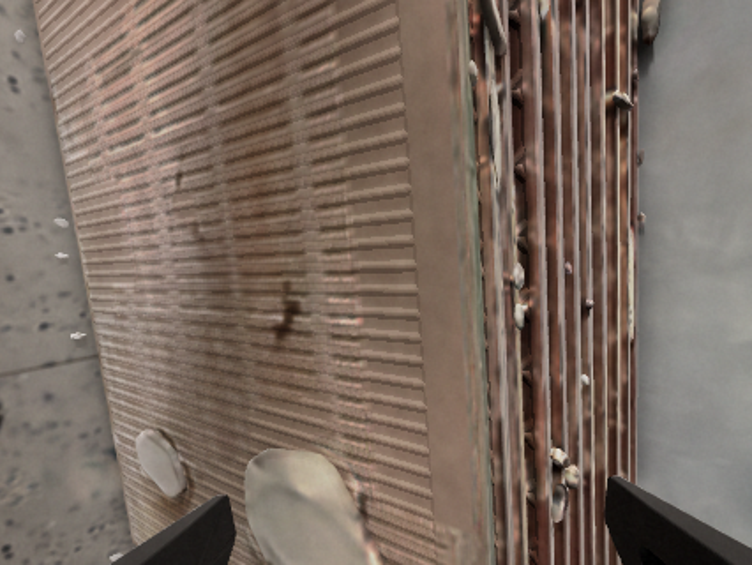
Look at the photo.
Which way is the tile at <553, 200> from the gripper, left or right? right
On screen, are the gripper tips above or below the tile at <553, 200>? below
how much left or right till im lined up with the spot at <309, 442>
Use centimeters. left by 4.0 cm
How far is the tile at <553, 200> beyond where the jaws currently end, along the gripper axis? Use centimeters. about 3.7 cm
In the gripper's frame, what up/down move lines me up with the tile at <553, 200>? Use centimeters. up by 7.7 cm
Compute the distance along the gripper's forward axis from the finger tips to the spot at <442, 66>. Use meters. about 0.023 m
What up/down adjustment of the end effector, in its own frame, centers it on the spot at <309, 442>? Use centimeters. down by 1.2 cm
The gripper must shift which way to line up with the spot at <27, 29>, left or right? left
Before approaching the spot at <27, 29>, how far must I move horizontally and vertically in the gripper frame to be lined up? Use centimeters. left by 21.5 cm / up by 16.8 cm
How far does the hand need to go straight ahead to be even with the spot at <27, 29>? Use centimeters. about 15.3 cm
